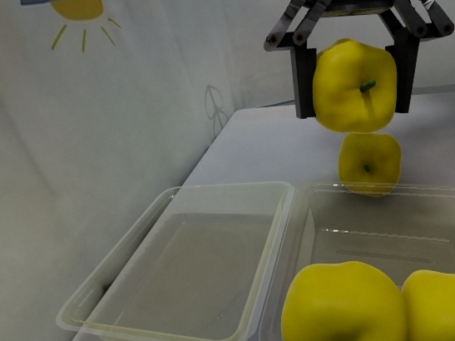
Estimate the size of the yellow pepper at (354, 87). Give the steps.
True size ≈ 7.2 cm
Edge pixels: (354, 39), (354, 132)
Size in the image = 132 - 39 = 93 px
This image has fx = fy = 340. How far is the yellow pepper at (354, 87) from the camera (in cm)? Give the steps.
Depth = focal length * true size / size in the image = 340 * 7.2 / 93 = 26.3 cm
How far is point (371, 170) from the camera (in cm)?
37.9
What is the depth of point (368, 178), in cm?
38.0
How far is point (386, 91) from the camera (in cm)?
25.7
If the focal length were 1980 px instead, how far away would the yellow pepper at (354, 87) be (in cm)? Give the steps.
Depth = focal length * true size / size in the image = 1980 * 7.2 / 93 = 153.3 cm
